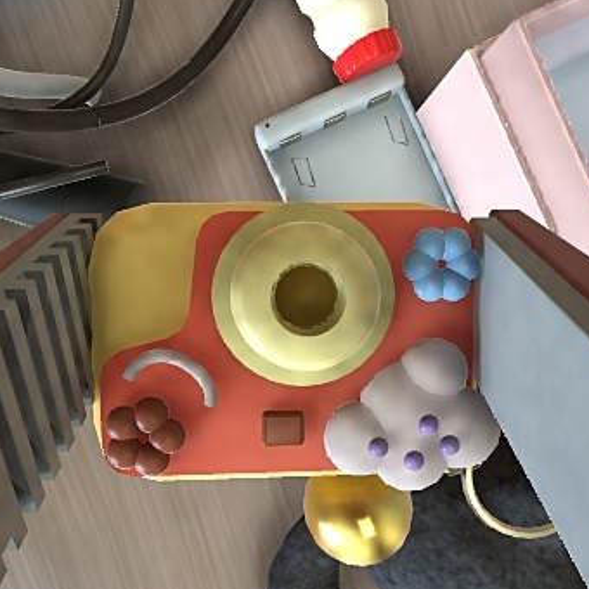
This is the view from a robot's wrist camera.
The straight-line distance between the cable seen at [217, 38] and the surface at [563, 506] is 163 mm.
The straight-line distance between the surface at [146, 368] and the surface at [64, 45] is 149 mm.
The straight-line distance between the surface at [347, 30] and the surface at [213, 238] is 114 mm.
